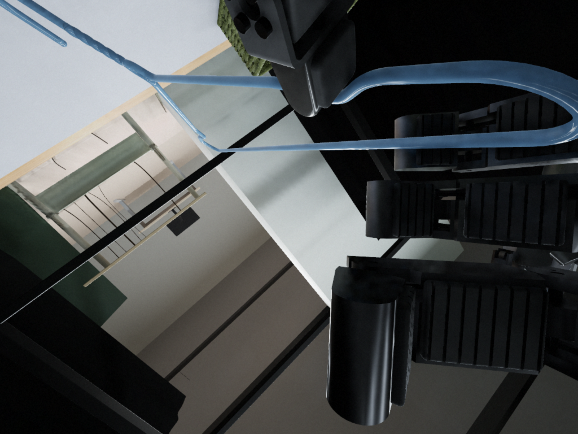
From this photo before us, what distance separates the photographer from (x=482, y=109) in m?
0.102

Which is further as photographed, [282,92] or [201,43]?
[282,92]

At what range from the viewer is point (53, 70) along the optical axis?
1.068 ft

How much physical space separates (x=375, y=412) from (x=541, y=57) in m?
1.468

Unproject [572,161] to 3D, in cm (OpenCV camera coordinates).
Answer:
(10.1, -2.0, 8.8)

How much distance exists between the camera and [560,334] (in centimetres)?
6.6

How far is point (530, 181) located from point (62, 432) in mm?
1983

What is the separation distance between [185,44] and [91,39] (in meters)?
0.401

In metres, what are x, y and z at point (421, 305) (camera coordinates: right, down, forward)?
(0.035, 0.023, 0.065)

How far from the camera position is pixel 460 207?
97 millimetres

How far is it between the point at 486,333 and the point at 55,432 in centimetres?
193.9

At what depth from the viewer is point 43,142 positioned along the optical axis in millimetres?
444

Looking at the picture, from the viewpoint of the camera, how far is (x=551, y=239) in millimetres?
78

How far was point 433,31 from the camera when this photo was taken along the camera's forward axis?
115.3 cm

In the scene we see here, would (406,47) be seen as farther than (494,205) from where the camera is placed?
Yes

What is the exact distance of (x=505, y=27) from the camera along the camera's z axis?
3.108 feet

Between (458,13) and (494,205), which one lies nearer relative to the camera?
(494,205)
